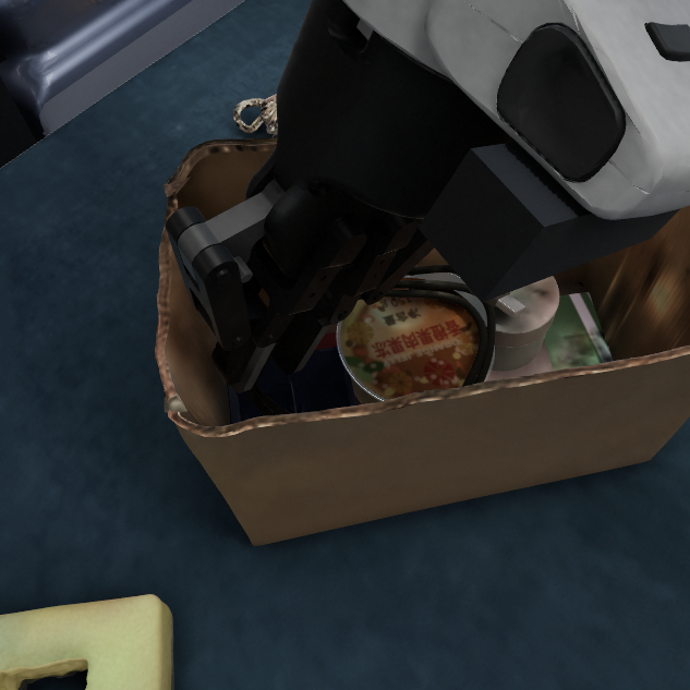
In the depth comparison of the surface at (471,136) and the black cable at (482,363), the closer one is the surface at (471,136).
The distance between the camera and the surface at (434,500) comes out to 386 mm.
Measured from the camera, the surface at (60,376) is 451 mm away.
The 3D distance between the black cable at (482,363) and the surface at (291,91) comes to 197 mm.
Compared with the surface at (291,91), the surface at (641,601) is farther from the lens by 155 mm.
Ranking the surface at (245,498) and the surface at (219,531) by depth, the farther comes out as the surface at (219,531).
